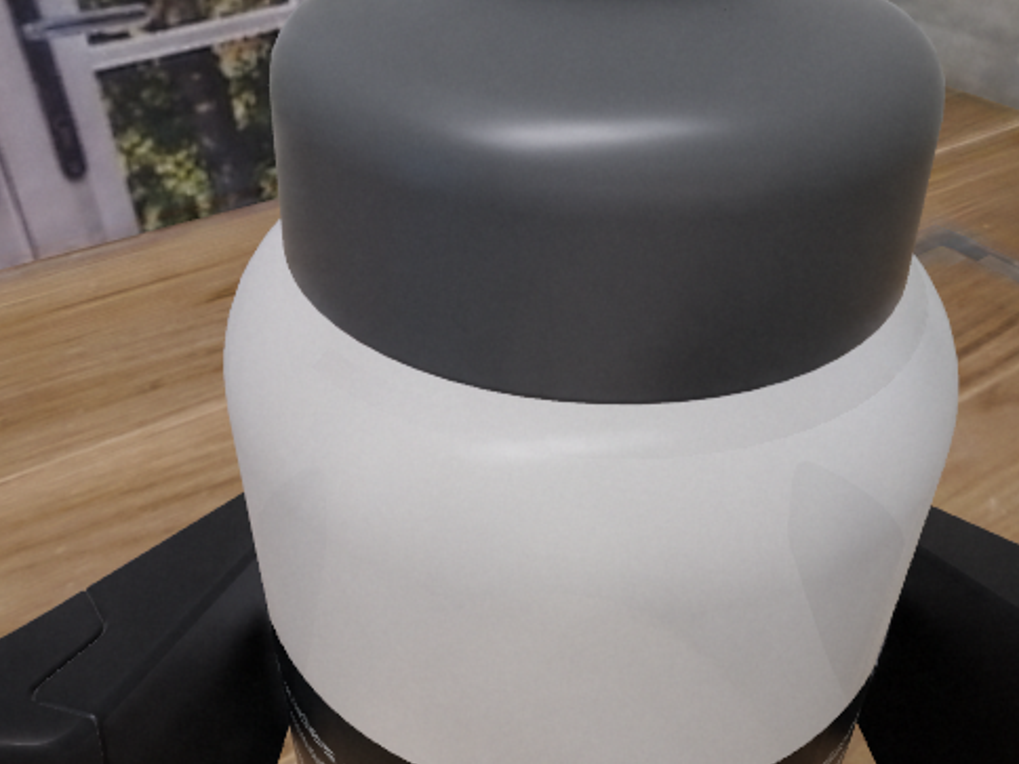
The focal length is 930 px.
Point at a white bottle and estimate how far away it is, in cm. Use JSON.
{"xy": [708, 434], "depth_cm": 5.6}
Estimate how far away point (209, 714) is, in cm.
7.1
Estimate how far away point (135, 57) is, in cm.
48.7
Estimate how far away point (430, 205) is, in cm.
5.1
